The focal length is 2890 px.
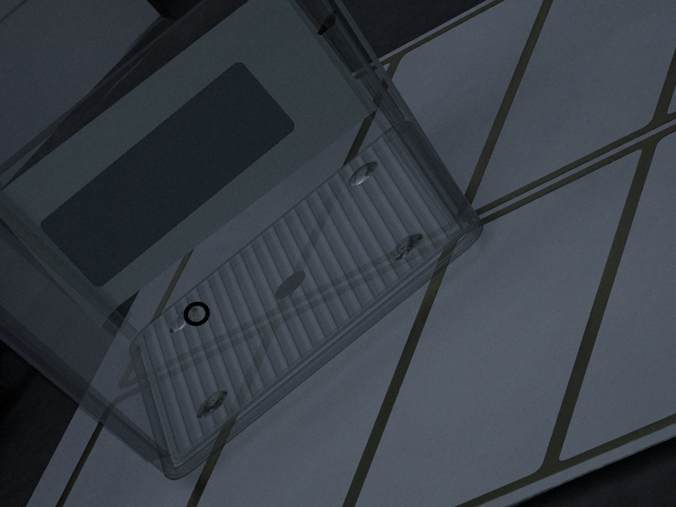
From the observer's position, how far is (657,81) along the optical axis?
590mm

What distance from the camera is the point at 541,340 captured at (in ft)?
1.750

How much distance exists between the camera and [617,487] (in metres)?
0.483

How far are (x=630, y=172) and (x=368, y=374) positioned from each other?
0.215 feet

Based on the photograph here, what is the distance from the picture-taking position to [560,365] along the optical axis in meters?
0.520

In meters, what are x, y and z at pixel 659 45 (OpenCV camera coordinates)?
(0.067, -0.043, 0.603)

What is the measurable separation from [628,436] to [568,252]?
78mm

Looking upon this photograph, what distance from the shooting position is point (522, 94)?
2.075 ft

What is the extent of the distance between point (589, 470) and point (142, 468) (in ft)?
0.501

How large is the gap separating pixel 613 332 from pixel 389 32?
0.769 feet

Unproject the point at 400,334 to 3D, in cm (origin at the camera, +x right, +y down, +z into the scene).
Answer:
(1.2, 1.6, 57.7)

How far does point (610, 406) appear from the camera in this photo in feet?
1.628

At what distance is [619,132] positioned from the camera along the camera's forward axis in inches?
22.94

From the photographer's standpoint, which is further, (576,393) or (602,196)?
(602,196)

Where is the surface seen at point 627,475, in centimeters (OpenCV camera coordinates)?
(4.9, 3.7, 48.4)

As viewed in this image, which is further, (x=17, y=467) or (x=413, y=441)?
(x=17, y=467)

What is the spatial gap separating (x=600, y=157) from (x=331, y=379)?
0.230 ft

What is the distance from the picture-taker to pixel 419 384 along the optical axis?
553 mm

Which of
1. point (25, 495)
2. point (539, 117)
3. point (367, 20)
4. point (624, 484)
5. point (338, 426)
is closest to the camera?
point (624, 484)

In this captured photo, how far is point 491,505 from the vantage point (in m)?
0.497

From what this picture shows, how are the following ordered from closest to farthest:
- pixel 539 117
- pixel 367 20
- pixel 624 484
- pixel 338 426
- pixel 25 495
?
pixel 624 484
pixel 338 426
pixel 539 117
pixel 25 495
pixel 367 20

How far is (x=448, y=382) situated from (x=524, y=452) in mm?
44

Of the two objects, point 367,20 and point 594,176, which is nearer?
point 594,176
